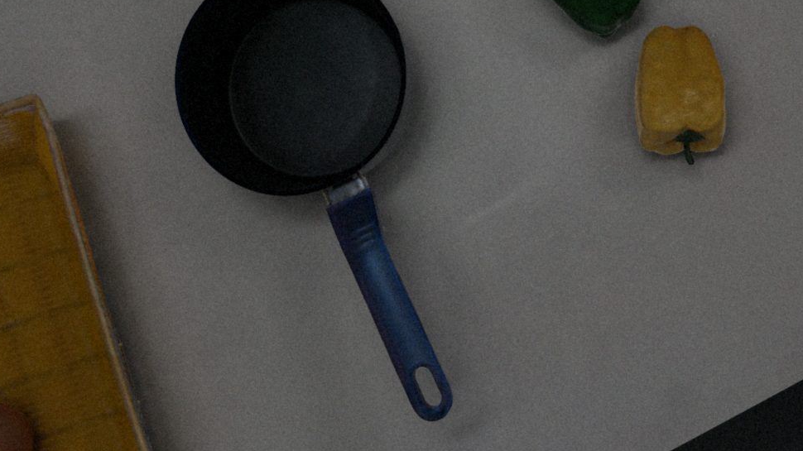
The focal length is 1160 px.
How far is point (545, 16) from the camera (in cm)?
89.6
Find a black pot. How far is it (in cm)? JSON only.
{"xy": [315, 42], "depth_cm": 91.5}
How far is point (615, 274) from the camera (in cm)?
86.6
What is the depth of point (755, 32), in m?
0.87
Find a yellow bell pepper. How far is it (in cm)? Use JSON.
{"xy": [687, 55], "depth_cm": 82.5}
